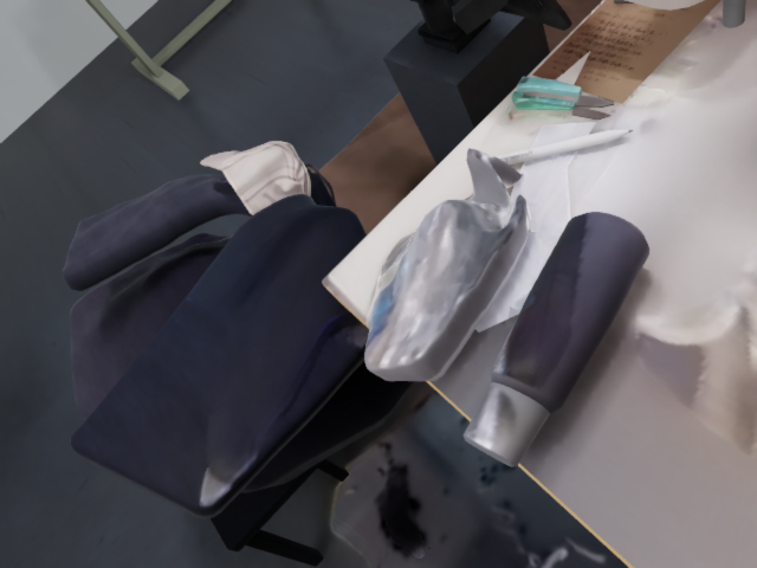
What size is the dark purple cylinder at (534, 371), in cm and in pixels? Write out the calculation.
Actual span ≈ 18.8 cm
Endpoints: (489, 455), (620, 217)
Span in the image = √((620 - 489)² + (455 - 217)²) = 272 px
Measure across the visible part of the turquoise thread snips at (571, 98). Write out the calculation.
Actual span ≈ 10.2 cm
Endpoints: (514, 91), (613, 104)
Span in the image = √((613 - 514)² + (104 - 91)²) = 100 px
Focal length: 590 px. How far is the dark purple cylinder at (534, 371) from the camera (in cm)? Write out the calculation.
Depth = focal length × actual span / span in the image = 590 × 18.8 / 272 = 40.8 cm
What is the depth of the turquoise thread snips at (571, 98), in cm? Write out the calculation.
Depth = focal length × actual span / span in the image = 590 × 10.2 / 100 = 60.2 cm
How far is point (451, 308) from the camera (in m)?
0.446
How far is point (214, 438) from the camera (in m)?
0.620
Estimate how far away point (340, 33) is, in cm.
228.0
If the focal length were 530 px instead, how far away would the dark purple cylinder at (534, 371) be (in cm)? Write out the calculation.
Depth = focal length × actual span / span in the image = 530 × 18.8 / 272 = 36.6 cm
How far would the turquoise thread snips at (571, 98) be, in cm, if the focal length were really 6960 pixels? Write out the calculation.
Depth = focal length × actual span / span in the image = 6960 × 10.2 / 100 = 709.9 cm
